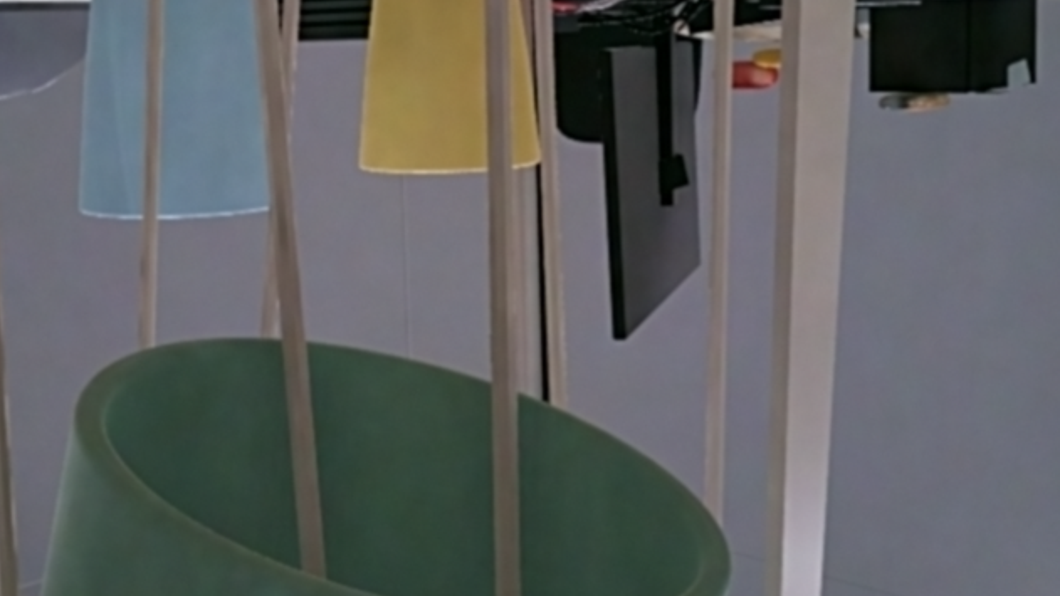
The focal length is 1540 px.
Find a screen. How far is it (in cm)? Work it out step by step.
Position in the image: (657, 175)
Endpoints: (644, 45), (657, 308)
Size in the image = √((657 − 644)² + (308 − 45)²) = 263 px
Actual size ≈ 32.2 cm
Distance = focal length × actual size ÷ size in the image = 1540 × 32.2 ÷ 263 = 188.5 cm
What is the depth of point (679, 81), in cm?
204.1
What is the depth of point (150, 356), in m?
0.160
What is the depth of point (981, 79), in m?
1.832
